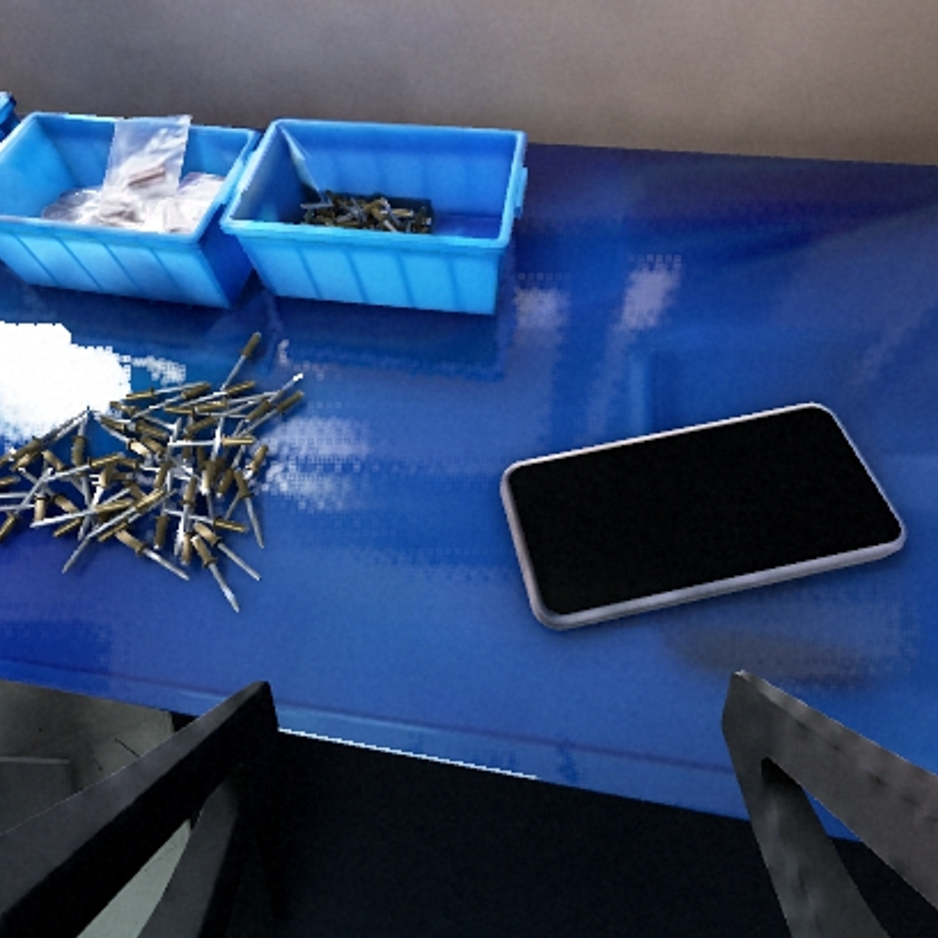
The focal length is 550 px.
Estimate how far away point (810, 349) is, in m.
0.295
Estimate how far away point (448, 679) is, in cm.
22.5
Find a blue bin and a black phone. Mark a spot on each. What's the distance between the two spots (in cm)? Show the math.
Blue bin: at (365, 163), depth ≈ 32.9 cm
Black phone: at (652, 542), depth ≈ 23.7 cm
Offset in the image plane ≈ 26.1 cm
Depth offset = 32.9 − 23.7 = 9.2 cm
Distance = √(offset in the image plane² + depth offset²) = √(26.1² + 9.2²) = 27.7 cm
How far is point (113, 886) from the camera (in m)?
0.064
